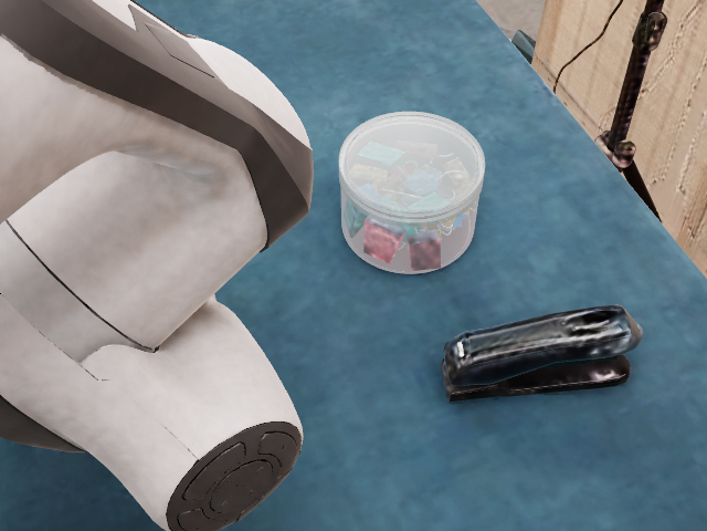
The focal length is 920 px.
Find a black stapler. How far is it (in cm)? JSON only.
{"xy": [513, 357], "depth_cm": 55.2}
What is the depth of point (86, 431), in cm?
36.7
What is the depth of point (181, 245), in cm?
35.4
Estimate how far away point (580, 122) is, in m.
1.678
